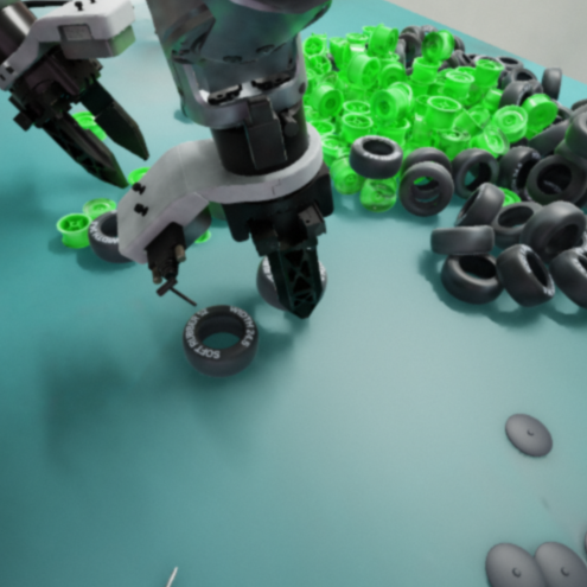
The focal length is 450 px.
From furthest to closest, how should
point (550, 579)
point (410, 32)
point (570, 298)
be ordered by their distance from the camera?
1. point (410, 32)
2. point (570, 298)
3. point (550, 579)

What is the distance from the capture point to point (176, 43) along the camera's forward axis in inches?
5.29

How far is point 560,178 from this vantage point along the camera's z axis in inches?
16.73

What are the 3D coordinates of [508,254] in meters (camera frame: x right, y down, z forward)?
(0.164, -0.030, 0.344)

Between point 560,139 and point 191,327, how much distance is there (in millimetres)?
409

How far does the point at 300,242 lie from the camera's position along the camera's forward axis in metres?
0.24

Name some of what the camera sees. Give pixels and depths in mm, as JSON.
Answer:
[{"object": "black rubber tire", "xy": [218, 324], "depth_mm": 319}, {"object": "dark grey disc", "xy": [569, 576], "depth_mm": 225}]

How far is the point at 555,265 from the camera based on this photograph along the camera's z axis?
1.162 ft

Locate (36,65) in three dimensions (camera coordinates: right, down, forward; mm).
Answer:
(-190, -168, 332)

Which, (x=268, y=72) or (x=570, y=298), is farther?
(x=570, y=298)

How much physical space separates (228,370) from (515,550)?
0.18 metres

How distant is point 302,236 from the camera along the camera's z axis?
0.809 feet

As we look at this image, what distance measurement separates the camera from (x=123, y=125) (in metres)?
0.40

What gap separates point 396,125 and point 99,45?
279 millimetres

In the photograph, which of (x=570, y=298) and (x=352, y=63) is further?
(x=352, y=63)

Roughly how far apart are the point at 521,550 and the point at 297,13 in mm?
262

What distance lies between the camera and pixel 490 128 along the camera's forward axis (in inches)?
17.82

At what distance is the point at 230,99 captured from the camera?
22.5 centimetres
